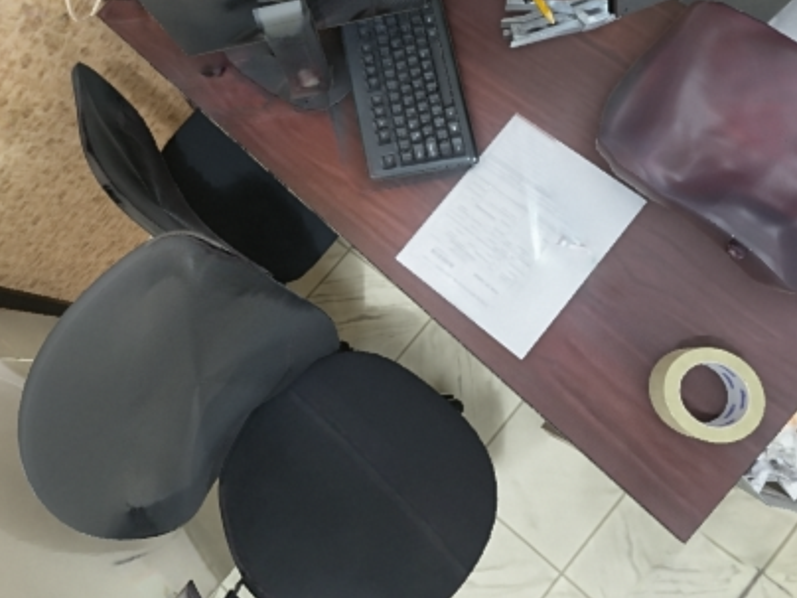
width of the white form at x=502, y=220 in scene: 21.8cm
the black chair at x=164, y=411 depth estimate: 89.2cm
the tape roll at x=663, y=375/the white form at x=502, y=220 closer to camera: The tape roll
